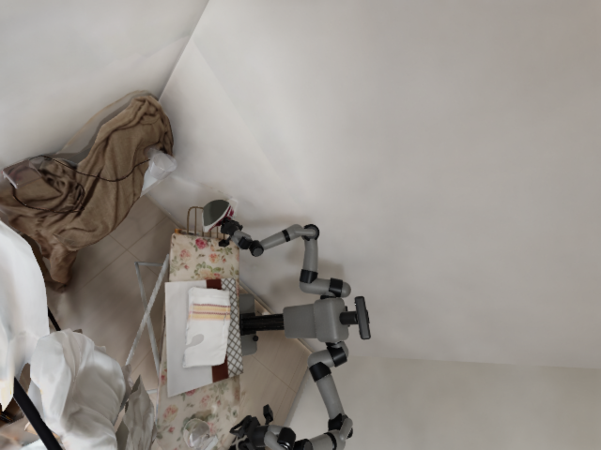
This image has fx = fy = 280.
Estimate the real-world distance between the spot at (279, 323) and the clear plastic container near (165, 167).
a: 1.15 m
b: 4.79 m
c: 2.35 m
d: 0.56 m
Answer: a
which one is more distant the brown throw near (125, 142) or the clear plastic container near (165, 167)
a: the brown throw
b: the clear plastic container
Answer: b
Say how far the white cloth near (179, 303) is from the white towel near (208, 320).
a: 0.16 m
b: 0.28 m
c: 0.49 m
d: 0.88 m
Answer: a
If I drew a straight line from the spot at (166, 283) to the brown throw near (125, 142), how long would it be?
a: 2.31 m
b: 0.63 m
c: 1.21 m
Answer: b
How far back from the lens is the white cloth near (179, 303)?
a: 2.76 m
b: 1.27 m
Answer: b
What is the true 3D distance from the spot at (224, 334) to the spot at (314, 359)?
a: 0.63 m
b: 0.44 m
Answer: b
